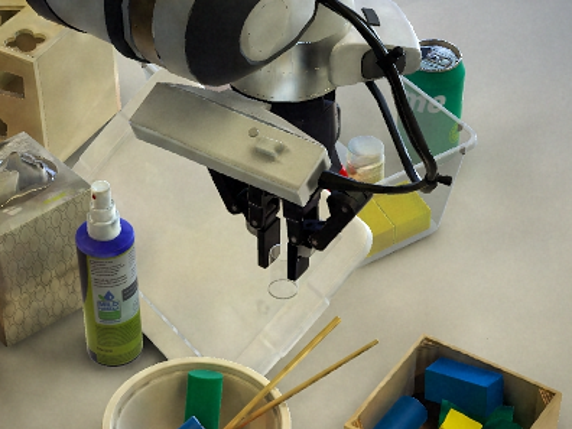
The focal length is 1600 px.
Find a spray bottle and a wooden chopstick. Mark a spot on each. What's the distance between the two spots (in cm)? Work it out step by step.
Spray bottle: at (110, 302), depth ≈ 137.6 cm
Wooden chopstick: at (357, 353), depth ≈ 128.6 cm
Difference across the image ≈ 20.7 cm
Depth difference = 137.6 − 128.6 = 9.0 cm
Total distance = √(difference across the image² + depth difference²) = √(20.7² + 9.0²) = 22.6 cm
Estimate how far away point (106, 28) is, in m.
0.964
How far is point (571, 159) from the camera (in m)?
1.631
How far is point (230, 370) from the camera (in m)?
1.346
